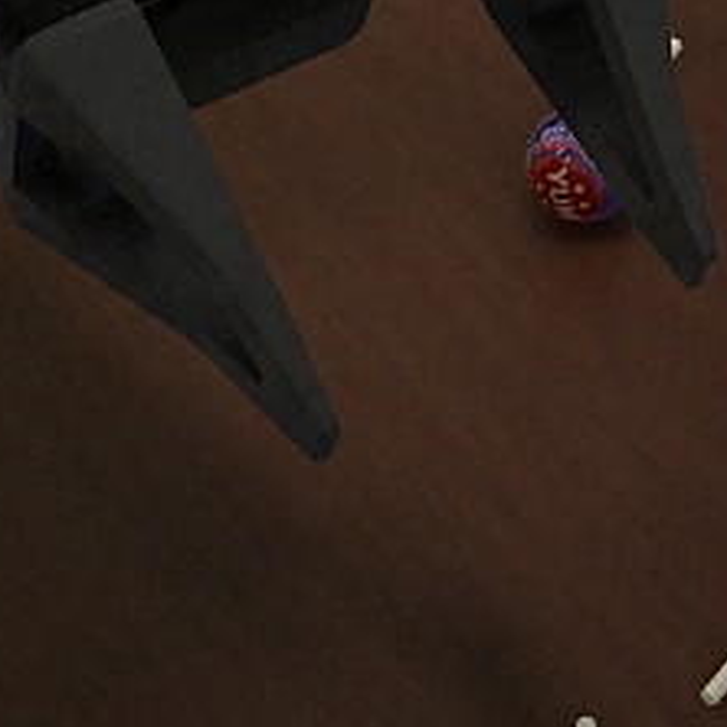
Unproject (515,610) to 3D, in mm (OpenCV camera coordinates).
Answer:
(31, 50, 805)

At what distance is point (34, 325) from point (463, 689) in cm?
14.9

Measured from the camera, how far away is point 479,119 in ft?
3.088

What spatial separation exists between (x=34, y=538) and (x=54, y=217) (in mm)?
163

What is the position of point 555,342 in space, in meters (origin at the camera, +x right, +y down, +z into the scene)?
(0.042, -0.005, 0.874)

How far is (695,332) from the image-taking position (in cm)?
87.6

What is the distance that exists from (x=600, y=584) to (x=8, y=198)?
0.184 metres

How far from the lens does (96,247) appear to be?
673 mm

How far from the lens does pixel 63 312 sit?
34.81 inches

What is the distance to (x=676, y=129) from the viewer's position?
658mm

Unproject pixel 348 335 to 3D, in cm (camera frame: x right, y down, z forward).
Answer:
(-0.3, -0.6, 87.7)

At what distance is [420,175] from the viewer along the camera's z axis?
92.4cm

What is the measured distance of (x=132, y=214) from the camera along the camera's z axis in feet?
2.220

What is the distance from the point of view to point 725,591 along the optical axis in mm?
809

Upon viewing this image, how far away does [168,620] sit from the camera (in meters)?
0.804
